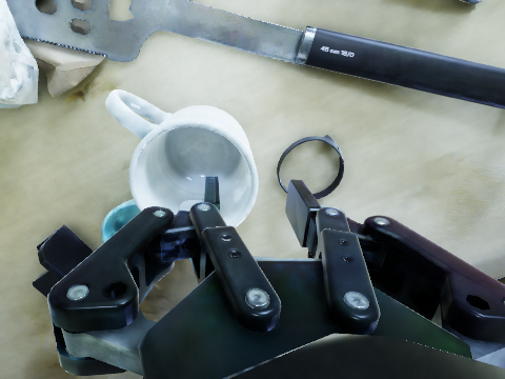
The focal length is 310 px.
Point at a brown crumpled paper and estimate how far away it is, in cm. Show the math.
Position in the image: (67, 64)
Endpoints: (51, 96), (63, 47)
Apparent size = sqrt((63 - 51)^2 + (96 - 47)^2) = 50 px
Real size: about 4.1 cm
Distance = focal length * real size / apparent size = 310 * 4.1 / 50 = 25.4 cm
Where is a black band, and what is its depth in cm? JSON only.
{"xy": [331, 143], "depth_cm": 25.9}
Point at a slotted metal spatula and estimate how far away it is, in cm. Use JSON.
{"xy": [253, 38], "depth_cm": 24.4}
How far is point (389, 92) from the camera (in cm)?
25.7
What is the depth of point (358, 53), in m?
0.229
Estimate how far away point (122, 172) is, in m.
0.301
